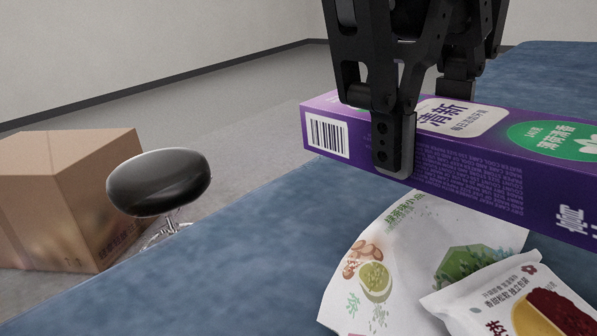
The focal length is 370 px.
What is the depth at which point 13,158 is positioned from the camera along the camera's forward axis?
1.41 metres

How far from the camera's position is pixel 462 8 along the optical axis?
0.18 metres

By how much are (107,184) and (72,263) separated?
1.849 feet

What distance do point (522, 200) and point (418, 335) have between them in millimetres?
94

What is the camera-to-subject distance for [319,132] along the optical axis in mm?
245

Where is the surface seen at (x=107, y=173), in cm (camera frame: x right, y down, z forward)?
(-75.7, 2.2, 145.9)

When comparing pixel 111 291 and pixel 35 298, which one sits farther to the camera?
pixel 35 298

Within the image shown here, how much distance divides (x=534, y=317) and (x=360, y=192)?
0.20 m

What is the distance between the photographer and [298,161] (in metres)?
2.14

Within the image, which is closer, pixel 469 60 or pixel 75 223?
pixel 469 60

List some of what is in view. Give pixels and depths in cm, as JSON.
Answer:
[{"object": "stool", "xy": [160, 177], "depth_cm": 108.7}]

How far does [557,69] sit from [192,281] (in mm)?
720

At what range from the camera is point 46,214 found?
1.34 meters

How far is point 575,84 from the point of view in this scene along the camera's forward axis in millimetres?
581

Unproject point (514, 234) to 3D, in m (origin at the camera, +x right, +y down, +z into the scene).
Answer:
(0.144, 0.045, 0.246)

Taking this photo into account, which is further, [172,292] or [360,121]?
[172,292]

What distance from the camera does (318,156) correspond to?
0.45 metres

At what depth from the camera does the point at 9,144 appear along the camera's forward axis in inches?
61.56
